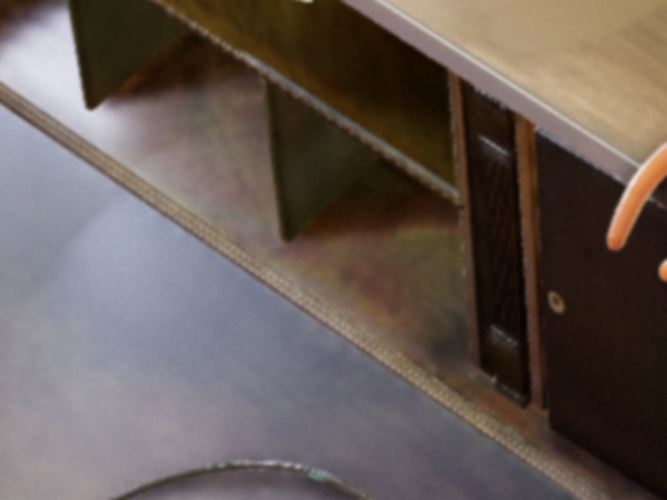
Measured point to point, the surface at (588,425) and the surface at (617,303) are 0.11 m apart.
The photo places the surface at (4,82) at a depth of 2.40 m.
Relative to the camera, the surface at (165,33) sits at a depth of 2.40 m.
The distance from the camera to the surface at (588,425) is 2.23 m.
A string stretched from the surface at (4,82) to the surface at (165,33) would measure 0.08 m.
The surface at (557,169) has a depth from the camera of 2.09 m.
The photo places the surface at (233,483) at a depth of 2.26 m.
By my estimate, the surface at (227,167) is 2.36 m from the camera.
